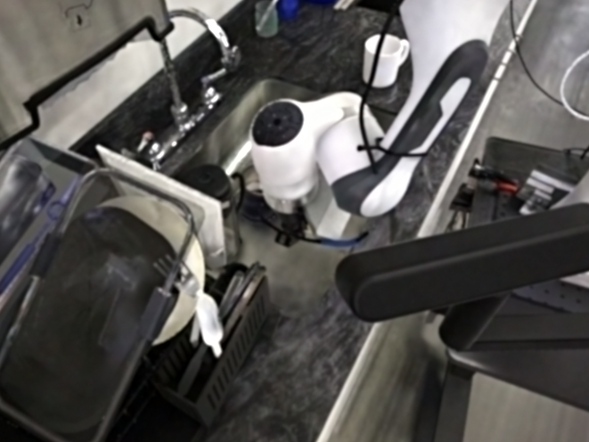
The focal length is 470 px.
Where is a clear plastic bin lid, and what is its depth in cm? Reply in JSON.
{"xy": [111, 313], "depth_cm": 55.1}
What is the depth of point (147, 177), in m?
0.70
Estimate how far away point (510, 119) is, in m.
2.11
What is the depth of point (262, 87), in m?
1.16
